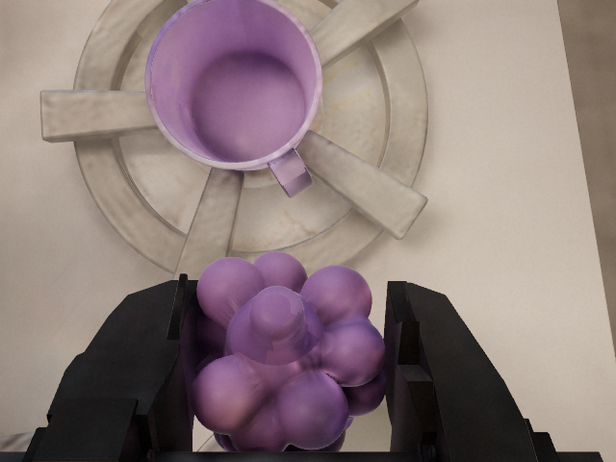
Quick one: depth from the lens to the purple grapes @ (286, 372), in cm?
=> 11.8 cm
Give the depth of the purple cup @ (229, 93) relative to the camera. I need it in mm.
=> 245 mm
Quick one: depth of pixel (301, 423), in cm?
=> 11.6 cm
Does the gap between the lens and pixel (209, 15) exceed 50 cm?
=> no
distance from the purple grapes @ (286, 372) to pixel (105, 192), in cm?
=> 15.3 cm
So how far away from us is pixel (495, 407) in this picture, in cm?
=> 10.4 cm
